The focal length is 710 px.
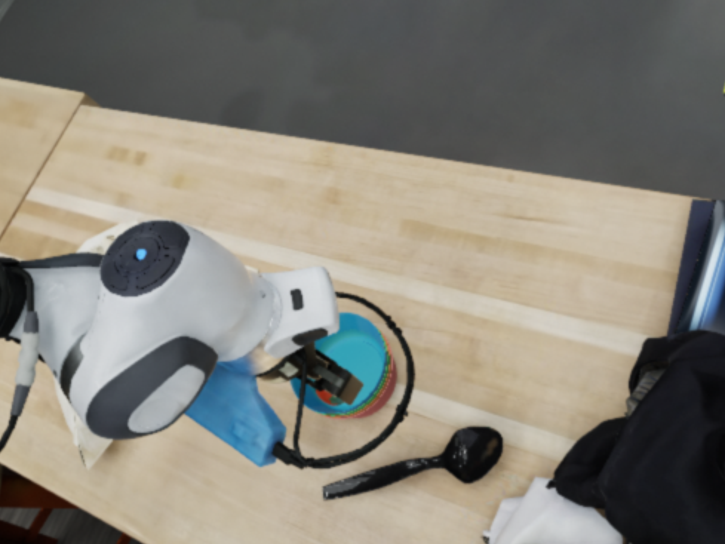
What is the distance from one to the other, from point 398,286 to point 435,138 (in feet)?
4.571

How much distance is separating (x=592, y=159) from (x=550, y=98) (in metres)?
0.256

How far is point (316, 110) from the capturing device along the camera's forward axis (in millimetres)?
2450

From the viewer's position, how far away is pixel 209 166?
3.683 feet

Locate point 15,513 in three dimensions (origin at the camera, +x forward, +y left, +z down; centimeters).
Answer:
(223.3, 107.6, 74.9)

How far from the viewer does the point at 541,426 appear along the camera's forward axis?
2.503 ft

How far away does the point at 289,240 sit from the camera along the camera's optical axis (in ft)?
3.281

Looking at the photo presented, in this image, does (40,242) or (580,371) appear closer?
(580,371)

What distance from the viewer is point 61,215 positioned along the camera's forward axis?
3.973ft

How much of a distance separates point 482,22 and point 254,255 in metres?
1.636

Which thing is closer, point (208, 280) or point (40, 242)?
point (208, 280)

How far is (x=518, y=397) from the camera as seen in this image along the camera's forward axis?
0.785m

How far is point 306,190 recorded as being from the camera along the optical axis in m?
1.026

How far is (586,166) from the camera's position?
197.8cm

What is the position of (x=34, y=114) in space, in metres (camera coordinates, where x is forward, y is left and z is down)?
(1.363, 0.623, -0.299)

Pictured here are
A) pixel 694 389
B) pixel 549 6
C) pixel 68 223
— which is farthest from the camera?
pixel 549 6

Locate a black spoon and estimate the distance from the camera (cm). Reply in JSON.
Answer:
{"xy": [467, 467], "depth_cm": 77.3}

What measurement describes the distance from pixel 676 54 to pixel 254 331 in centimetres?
184.7
